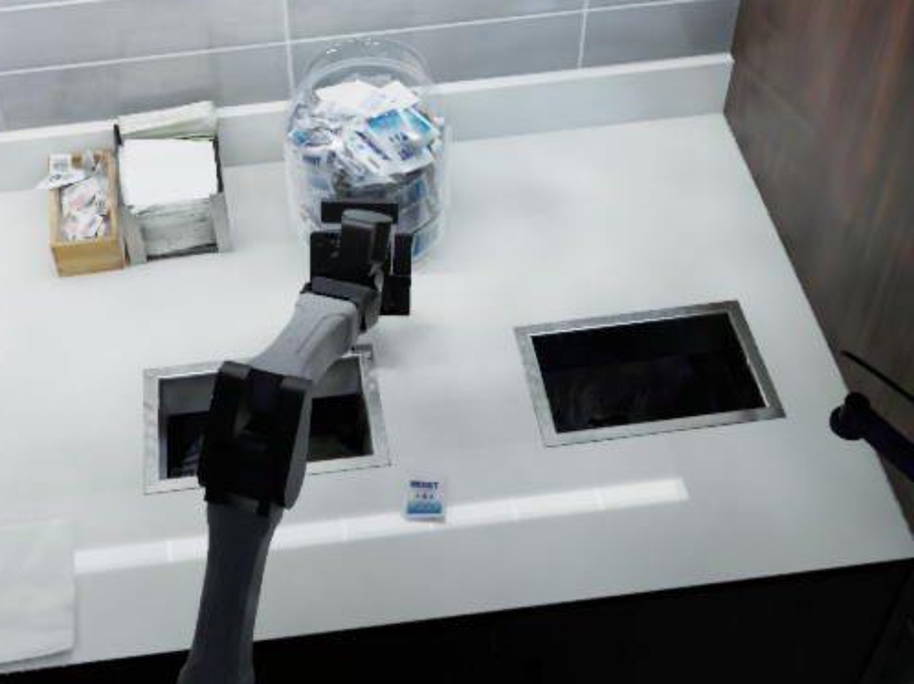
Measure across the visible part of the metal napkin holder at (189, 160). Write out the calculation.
True size ≈ 16.2 cm
Opposite edges: (165, 139), (179, 258)
Size in the image = √((179 − 165)² + (258 − 139)²) = 120 px
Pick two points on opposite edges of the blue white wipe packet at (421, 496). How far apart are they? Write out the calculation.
True size ≈ 5.2 cm
Opposite edges: (402, 496), (447, 496)
Size in the image = 447 − 402 = 45 px
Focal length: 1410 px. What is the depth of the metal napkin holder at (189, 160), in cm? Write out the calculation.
Depth = focal length × true size ÷ size in the image = 1410 × 16.2 ÷ 120 = 190.3 cm
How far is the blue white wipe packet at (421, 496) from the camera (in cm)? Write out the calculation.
Depth = focal length × true size ÷ size in the image = 1410 × 5.2 ÷ 45 = 162.9 cm
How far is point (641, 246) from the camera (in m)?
1.87
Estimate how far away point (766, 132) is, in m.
1.87
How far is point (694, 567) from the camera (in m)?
1.54
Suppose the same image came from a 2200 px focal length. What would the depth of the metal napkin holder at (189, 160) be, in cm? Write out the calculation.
Depth = focal length × true size ÷ size in the image = 2200 × 16.2 ÷ 120 = 297.0 cm
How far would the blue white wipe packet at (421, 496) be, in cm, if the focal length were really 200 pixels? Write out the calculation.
Depth = focal length × true size ÷ size in the image = 200 × 5.2 ÷ 45 = 23.1 cm
